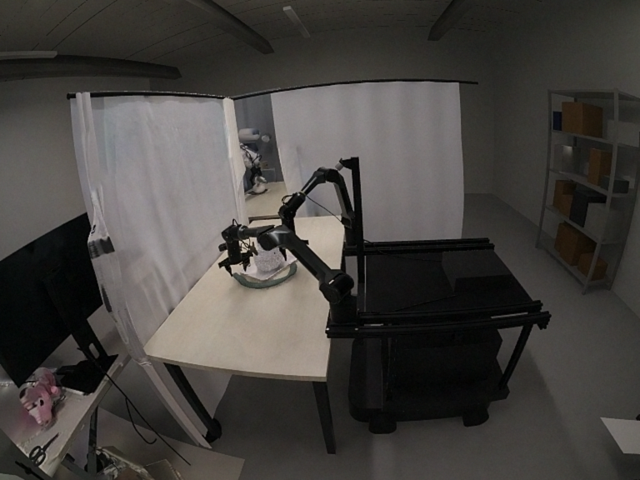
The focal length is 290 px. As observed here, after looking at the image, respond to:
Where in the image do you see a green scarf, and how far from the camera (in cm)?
(292,269), 132.6 cm

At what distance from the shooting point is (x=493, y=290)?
1007 millimetres

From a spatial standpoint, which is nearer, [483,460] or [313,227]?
[483,460]

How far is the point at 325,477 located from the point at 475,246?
1.360 m

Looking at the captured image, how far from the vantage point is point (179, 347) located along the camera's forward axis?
905mm

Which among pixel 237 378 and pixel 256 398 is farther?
pixel 237 378

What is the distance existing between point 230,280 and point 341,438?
98.6cm

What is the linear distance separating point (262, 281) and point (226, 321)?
0.307m

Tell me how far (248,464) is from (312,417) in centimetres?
44.0

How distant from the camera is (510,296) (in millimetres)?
951

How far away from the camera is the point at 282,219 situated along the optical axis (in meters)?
1.224

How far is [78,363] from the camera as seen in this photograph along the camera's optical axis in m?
0.779

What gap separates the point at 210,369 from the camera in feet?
2.721

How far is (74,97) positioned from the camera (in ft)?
1.899

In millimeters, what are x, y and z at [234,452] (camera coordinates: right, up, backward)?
(-440, -1094, -1142)

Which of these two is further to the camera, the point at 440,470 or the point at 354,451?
the point at 354,451

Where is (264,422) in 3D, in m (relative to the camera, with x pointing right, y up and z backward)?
(-0.304, -0.999, -1.326)

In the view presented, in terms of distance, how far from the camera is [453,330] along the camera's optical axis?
2.765 ft
